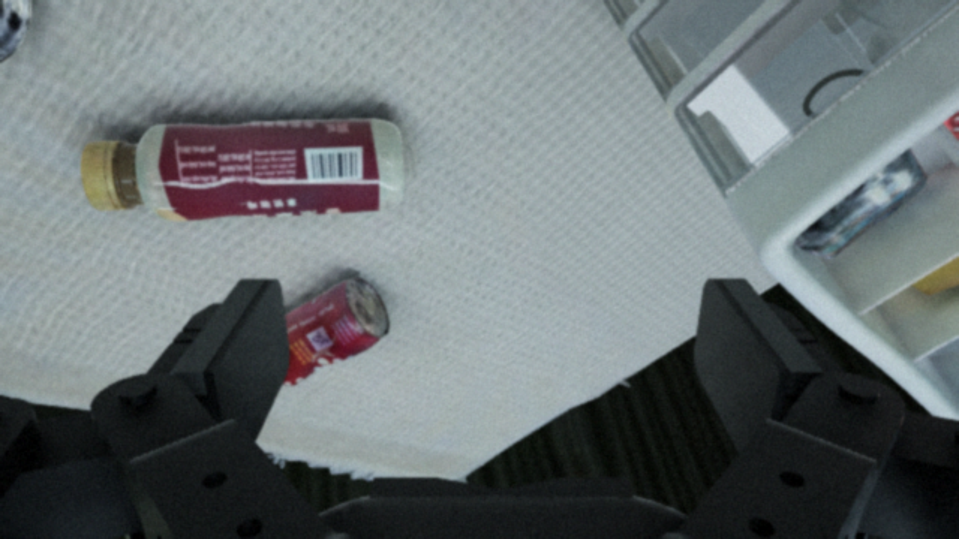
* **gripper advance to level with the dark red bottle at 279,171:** 23 centimeters
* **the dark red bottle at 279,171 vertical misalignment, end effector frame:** 4 centimeters down
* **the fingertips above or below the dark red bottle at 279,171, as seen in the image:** below
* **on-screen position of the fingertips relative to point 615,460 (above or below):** above
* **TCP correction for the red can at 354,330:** 9 centimeters left, then 17 centimeters down
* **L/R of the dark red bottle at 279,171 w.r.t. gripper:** left
